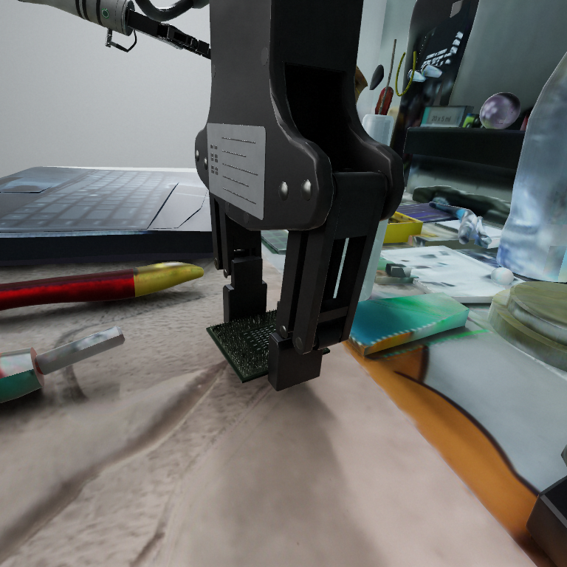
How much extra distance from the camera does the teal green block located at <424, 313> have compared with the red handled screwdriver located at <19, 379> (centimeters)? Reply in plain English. The difference in camera distance, the teal green block located at <424, 313> minus the red handled screwdriver located at <19, 379>, is 7.4 cm.
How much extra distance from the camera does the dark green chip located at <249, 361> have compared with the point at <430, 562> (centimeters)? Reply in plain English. The difference in camera distance, the dark green chip located at <249, 361> minus the point at <430, 562>, is 4.1 cm.
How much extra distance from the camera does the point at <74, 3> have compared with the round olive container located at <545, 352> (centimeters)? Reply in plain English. The difference in camera distance, the point at <74, 3> minus the round olive container located at <545, 352>, is 43.5 cm.
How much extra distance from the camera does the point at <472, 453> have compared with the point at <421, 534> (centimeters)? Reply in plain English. The difference in camera distance, the point at <472, 453> minus the point at <421, 534>, is 2.8 cm.
